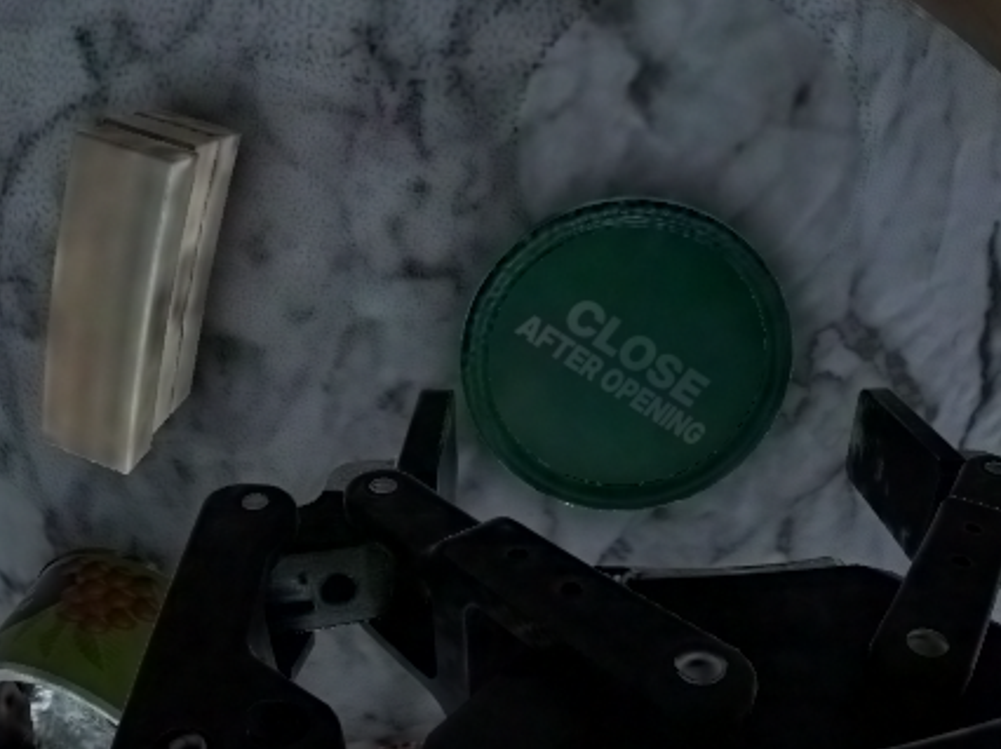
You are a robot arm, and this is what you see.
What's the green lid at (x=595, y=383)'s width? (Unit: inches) 3.4 in
